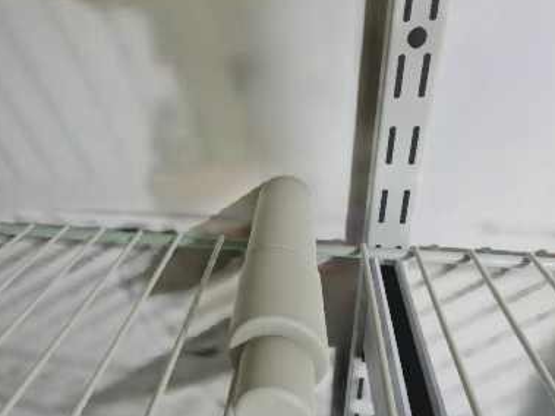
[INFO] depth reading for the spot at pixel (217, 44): 21.8cm
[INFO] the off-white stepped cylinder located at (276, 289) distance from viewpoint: 14.3cm
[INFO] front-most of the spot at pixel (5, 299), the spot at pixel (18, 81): The spot at pixel (18, 81)
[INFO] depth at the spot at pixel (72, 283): 29.4cm
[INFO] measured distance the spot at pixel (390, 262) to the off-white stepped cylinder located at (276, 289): 11.6cm
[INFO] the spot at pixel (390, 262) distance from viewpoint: 24.2cm
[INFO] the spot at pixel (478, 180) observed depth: 24.0cm
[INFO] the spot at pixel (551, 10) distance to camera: 20.6cm
